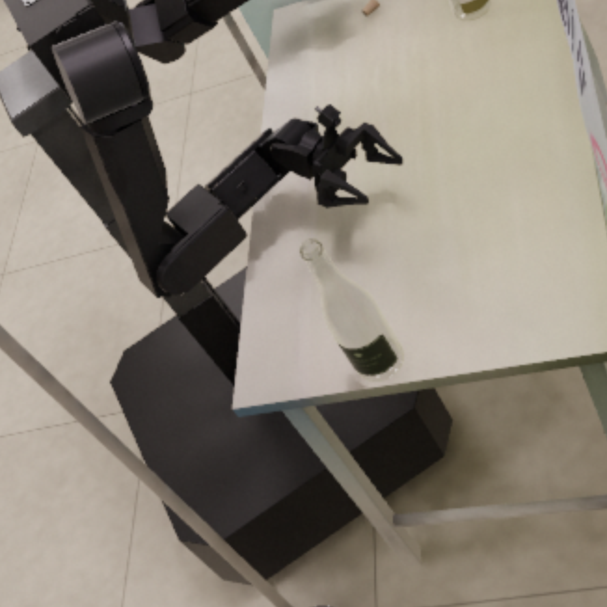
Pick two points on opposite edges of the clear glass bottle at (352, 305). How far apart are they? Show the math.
Real span: about 7.2 cm
Opposite edges: (325, 322), (370, 295)
Apparent span = sqrt((370 - 325)^2 + (322 - 295)^2) = 52 px
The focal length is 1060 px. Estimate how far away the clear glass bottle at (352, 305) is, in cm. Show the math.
Depth = focal length * real span / apparent span = 1060 * 7.2 / 52 = 146.8 cm
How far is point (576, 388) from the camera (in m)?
2.256
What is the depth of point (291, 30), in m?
2.225
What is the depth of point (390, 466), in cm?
218.6
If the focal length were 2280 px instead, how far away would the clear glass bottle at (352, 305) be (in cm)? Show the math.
Depth = focal length * real span / apparent span = 2280 * 7.2 / 52 = 315.7 cm
